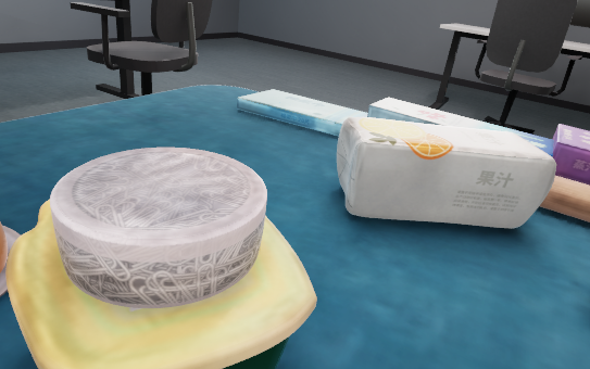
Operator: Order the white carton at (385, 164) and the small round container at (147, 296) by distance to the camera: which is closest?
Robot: small round container
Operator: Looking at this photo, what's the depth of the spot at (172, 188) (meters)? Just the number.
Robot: 0.125
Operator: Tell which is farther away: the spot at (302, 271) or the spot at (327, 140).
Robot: spot at (327, 140)
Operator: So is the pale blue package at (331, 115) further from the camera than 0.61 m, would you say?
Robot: No.
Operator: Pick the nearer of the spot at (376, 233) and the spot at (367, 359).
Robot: spot at (367, 359)
